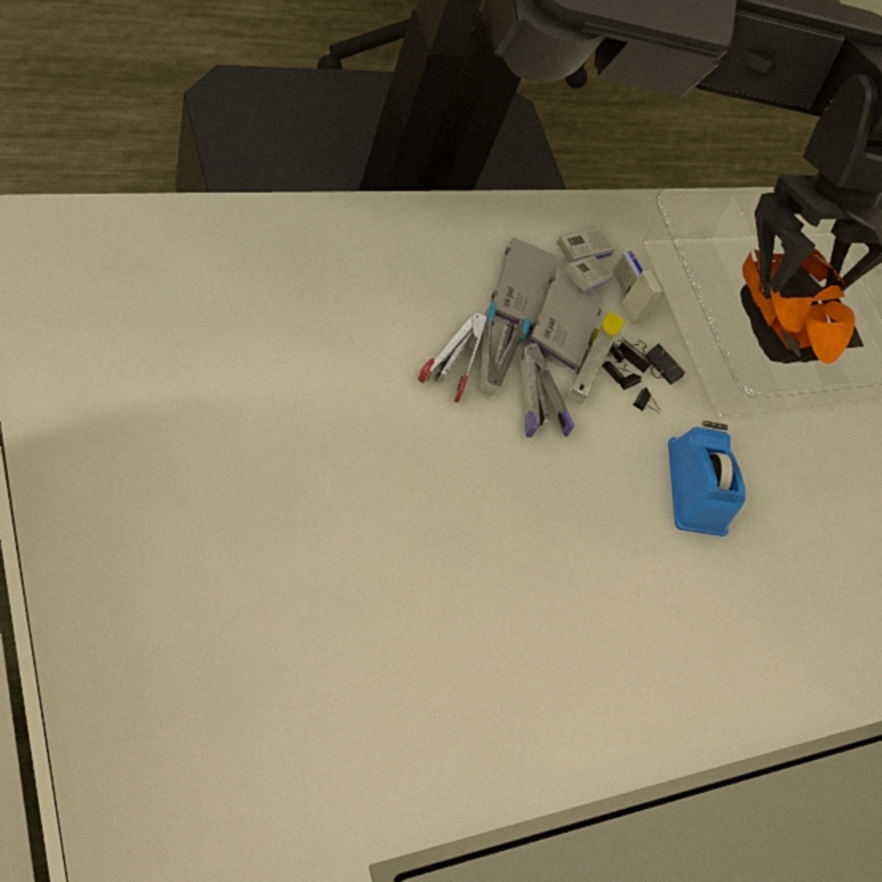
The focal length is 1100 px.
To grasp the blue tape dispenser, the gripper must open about 69 millimeters.
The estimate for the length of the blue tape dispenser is 107 millimeters.
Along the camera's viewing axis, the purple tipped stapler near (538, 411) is 992 millimeters out.
